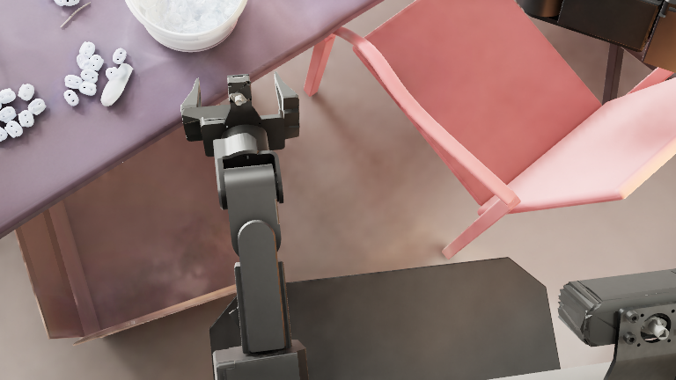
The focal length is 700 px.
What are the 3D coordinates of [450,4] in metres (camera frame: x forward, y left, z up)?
(1.296, -0.209, 0.344)

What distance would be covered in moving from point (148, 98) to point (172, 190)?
50.0 cm

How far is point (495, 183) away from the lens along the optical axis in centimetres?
101.6

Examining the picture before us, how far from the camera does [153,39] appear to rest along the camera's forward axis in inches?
38.73

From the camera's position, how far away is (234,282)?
1422mm

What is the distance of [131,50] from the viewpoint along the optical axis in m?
0.98

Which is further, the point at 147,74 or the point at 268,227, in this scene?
the point at 147,74

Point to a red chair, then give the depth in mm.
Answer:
[512, 108], 1271 mm

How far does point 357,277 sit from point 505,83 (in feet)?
1.47

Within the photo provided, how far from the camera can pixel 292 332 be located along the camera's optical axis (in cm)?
118.7

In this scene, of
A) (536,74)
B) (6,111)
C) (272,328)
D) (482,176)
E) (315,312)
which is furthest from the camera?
(536,74)

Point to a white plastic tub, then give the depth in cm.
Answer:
(186,46), 95.5 cm

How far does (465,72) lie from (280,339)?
68.3cm

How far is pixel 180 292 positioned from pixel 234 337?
27.6 cm

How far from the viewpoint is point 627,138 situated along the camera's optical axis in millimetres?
989

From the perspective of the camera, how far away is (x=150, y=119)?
3.150ft

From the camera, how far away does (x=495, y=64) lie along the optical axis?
50.56 inches

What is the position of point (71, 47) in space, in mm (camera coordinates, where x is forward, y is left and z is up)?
(965, 368, 198)

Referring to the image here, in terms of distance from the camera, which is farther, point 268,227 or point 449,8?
point 449,8
